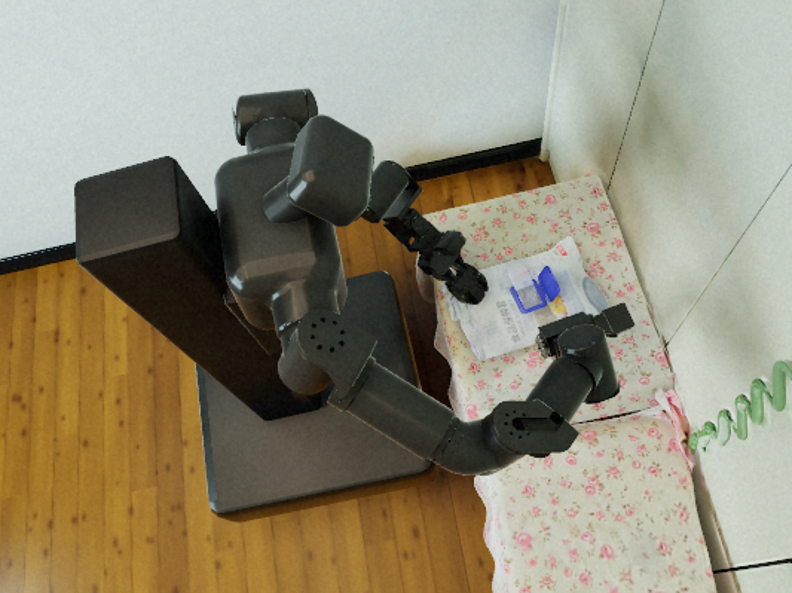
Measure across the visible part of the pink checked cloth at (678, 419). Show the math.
Real span ≈ 15.8 cm
Endpoints: (670, 389), (692, 466)
Apparent span = √((692 - 670)² + (466 - 389)²) = 80 px
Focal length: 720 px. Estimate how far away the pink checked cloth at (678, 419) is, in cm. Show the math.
Distance = focal length × real span / apparent span = 720 × 15.8 / 80 = 142.2 cm
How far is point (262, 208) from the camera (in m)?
1.111
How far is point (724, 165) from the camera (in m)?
1.101
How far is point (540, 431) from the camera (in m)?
1.036
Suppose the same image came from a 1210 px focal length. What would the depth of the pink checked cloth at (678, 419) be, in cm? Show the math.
Distance = focal length × real span / apparent span = 1210 × 15.8 / 80 = 239.0 cm
